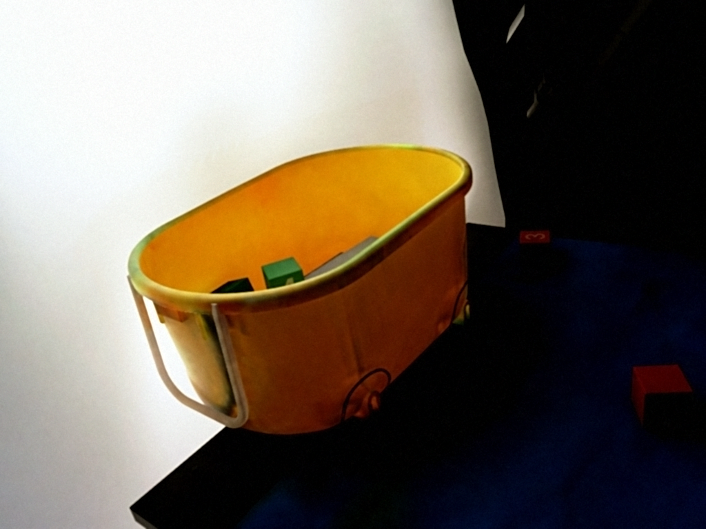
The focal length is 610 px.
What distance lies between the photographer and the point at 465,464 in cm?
40.9

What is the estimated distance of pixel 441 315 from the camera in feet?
1.65

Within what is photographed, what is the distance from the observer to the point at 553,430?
42.4 cm

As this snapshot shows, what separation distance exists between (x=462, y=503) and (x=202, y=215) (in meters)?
0.32

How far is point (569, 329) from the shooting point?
1.711 feet

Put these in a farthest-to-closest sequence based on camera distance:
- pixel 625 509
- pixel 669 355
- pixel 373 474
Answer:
pixel 669 355 → pixel 373 474 → pixel 625 509

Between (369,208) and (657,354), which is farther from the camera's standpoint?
(369,208)

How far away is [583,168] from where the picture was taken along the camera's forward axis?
0.55 m

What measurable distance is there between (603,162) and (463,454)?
27.9 cm

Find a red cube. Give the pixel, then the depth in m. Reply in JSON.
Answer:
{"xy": [540, 251], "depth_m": 0.611}

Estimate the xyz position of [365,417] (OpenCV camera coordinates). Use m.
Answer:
(0.009, 0.113, 0.452)

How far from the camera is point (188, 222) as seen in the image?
1.731 feet

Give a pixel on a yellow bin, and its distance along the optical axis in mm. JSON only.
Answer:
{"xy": [386, 305], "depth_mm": 436}

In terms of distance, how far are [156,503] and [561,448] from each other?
0.919ft

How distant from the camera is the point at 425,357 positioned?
0.52 m

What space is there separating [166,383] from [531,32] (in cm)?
40.2

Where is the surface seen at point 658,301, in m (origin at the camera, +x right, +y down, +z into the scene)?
(0.268, 0.032, 0.537)

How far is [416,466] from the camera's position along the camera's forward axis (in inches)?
16.30
